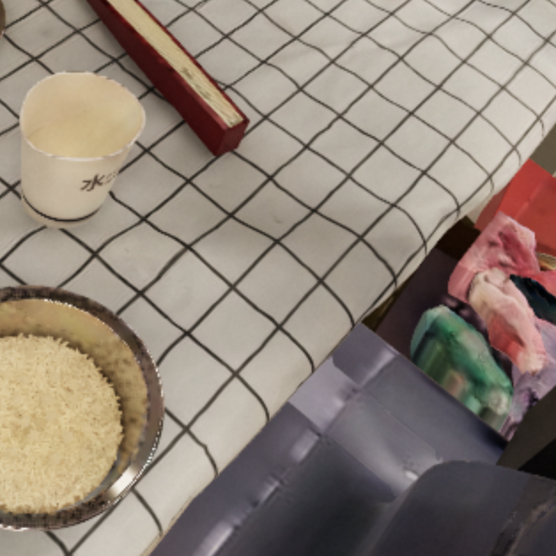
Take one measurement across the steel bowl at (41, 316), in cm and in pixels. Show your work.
Actual size ≈ 13.0 cm
Opposite edges: (32, 285), (32, 530)
Size in pixels = 530 − 285 = 245 px
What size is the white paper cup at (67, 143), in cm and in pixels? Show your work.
Actual size ≈ 10.2 cm
Opposite edges: (28, 215), (104, 76)
Size in pixels = √((104 − 28)² + (215 − 76)²) = 158 px
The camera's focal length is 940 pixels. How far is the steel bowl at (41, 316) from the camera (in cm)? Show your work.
Depth = focal length × actual size ÷ size in pixels = 940 × 13.0 ÷ 245 = 49.9 cm
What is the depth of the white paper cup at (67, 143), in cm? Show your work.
Depth = focal length × actual size ÷ size in pixels = 940 × 10.2 ÷ 158 = 60.7 cm
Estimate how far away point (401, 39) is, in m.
0.794
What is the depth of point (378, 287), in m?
0.626
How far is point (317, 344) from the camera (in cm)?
58.9
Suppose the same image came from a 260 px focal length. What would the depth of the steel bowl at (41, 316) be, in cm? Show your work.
Depth = focal length × actual size ÷ size in pixels = 260 × 13.0 ÷ 245 = 13.8 cm
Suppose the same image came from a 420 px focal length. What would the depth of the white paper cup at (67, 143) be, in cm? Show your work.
Depth = focal length × actual size ÷ size in pixels = 420 × 10.2 ÷ 158 = 27.1 cm
